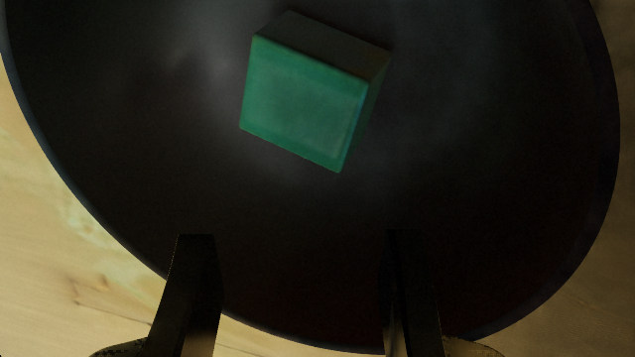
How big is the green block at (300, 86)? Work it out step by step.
Actual size ≈ 4.4 cm
Opposite edges: (248, 64), (370, 115)
Size in the image = √((370 − 248)² + (115 − 64)²) = 132 px
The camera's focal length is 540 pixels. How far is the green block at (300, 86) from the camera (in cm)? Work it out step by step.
Depth = focal length × actual size ÷ size in the image = 540 × 4.4 ÷ 132 = 18.0 cm
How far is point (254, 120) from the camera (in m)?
0.185
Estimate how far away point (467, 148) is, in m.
0.184
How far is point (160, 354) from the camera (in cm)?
8.9
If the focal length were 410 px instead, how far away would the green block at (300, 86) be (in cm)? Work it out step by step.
Depth = focal length × actual size ÷ size in the image = 410 × 4.4 ÷ 132 = 13.7 cm
